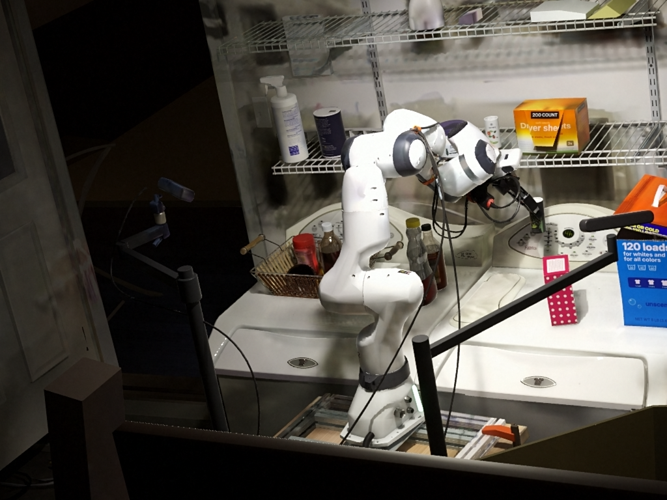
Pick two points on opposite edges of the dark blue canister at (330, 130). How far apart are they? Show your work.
Real size ≈ 15.6 cm
Edges: (325, 107), (336, 157)
Size in the image = √((336 - 325)² + (157 - 107)²) = 51 px
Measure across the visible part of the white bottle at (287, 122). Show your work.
Real size ≈ 27.2 cm
Edges: (274, 75), (299, 162)
Size in the image = √((299 - 274)² + (162 - 75)²) = 91 px
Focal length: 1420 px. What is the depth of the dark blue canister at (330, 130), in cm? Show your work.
Distance from the camera = focal length · real size / size in the image = 1420 · 15.6 / 51 = 434.4 cm
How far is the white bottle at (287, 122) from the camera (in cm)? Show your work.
Distance from the camera = focal length · real size / size in the image = 1420 · 27.2 / 91 = 424.4 cm
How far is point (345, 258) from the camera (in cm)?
330.3
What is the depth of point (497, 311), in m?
3.000
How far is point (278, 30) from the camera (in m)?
4.488
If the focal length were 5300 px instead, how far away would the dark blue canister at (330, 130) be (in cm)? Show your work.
Distance from the camera = focal length · real size / size in the image = 5300 · 15.6 / 51 = 1621.2 cm
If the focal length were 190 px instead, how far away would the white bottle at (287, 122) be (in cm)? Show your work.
Distance from the camera = focal length · real size / size in the image = 190 · 27.2 / 91 = 56.8 cm
